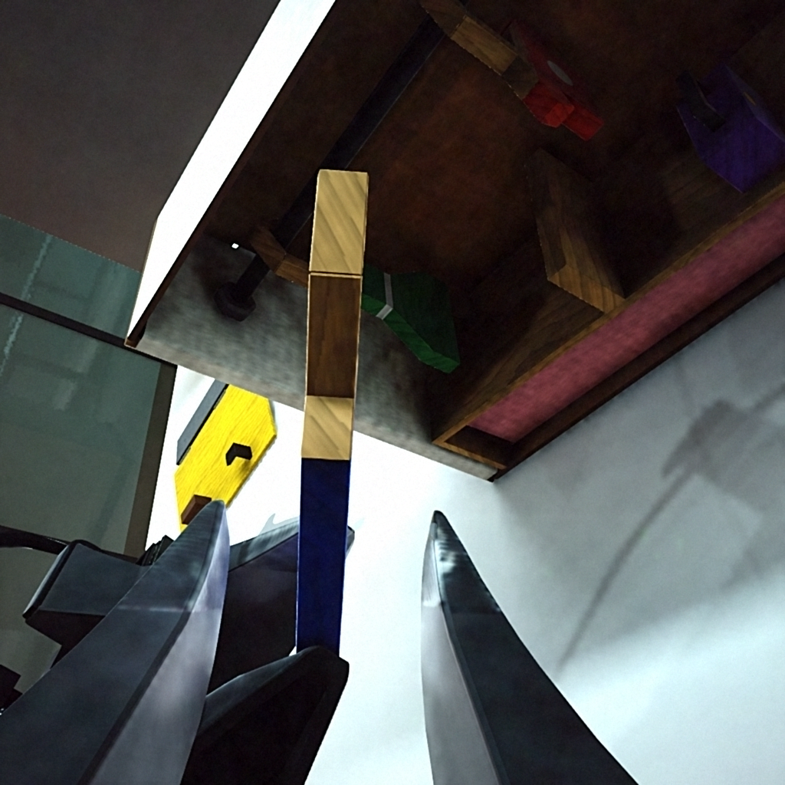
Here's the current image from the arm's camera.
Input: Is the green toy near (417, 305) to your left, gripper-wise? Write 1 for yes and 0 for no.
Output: 0
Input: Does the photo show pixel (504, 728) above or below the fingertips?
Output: below
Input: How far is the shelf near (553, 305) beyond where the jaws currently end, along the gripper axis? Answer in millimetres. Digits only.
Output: 151
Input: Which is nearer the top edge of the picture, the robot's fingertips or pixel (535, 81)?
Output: pixel (535, 81)
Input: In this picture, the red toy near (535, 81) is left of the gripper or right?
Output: right
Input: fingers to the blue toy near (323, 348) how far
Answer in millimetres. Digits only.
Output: 27
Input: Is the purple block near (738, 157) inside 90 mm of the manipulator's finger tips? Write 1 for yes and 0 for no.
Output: 0
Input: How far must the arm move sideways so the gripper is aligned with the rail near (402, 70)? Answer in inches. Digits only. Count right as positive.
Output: +0.5
